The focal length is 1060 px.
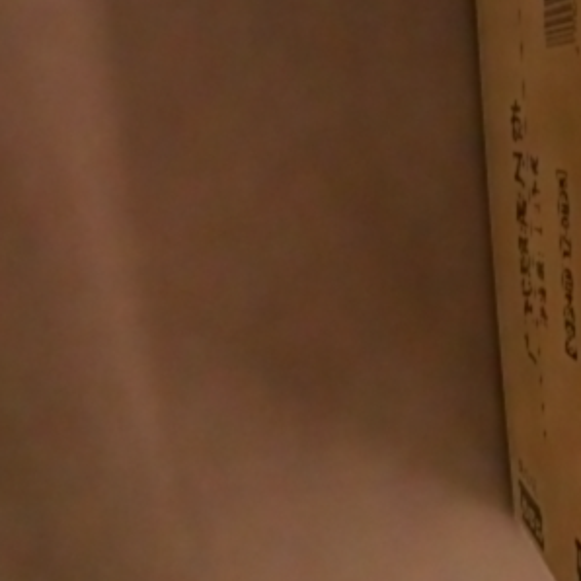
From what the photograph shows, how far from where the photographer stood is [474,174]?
573 millimetres

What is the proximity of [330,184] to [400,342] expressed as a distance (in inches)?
3.75

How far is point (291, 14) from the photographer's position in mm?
557

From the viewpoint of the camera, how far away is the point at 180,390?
1.931ft

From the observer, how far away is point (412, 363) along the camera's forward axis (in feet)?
1.935

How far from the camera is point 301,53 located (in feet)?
1.837

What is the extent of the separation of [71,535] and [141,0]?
295 millimetres

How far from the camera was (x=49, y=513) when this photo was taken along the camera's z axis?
59.8 cm

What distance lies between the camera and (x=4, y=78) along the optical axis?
0.558 metres

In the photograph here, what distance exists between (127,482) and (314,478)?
10.6 cm

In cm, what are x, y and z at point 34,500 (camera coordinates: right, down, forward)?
(-14.5, 11.8, 59.6)

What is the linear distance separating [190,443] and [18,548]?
116mm

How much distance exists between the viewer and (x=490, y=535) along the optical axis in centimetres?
60.8

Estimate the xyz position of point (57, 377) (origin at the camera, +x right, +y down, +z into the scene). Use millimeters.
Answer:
(-128, 48, 585)

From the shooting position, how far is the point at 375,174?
0.572 m

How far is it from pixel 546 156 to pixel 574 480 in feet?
0.456

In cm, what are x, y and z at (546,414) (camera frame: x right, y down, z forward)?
(11.9, 5.8, 49.2)
